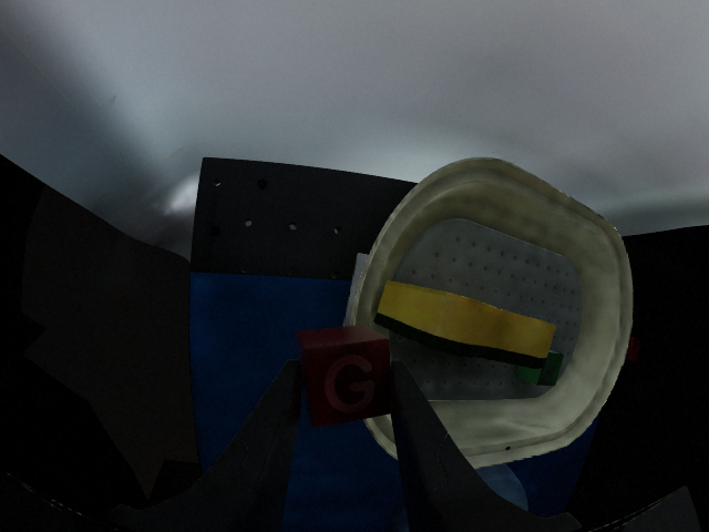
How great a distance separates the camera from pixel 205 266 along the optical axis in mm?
190

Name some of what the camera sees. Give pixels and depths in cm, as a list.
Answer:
- red cube (338,367): 10.2 cm

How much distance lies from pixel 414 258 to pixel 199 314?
15.1cm

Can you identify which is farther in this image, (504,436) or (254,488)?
(504,436)

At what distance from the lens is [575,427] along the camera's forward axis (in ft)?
0.774

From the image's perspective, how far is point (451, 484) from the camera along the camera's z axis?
0.205 feet

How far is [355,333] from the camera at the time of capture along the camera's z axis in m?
0.118

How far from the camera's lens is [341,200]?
0.700ft

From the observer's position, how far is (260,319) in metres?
0.200

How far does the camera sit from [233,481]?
0.062 meters

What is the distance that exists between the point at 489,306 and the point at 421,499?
0.356ft

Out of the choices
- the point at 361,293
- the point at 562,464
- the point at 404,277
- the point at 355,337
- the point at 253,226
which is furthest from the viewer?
the point at 562,464

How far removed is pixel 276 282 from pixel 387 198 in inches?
3.79

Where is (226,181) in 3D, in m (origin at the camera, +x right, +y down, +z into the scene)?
(-0.084, -0.055, 0.192)

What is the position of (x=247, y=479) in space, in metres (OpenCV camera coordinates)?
(-0.027, 0.053, 0.064)

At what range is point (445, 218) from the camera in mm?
233

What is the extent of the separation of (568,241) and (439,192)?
17.6 centimetres

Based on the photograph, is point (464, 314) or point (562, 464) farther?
point (562, 464)
